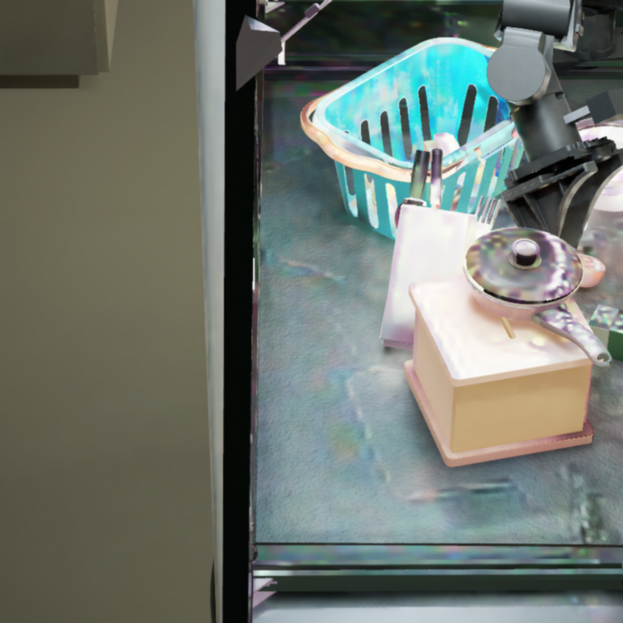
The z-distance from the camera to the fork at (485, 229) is 2.19 meters.
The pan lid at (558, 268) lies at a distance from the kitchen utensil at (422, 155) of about 0.20 meters.
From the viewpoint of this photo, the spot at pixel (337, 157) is 2.20 meters away.
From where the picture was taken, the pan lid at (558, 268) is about 2.00 meters away.
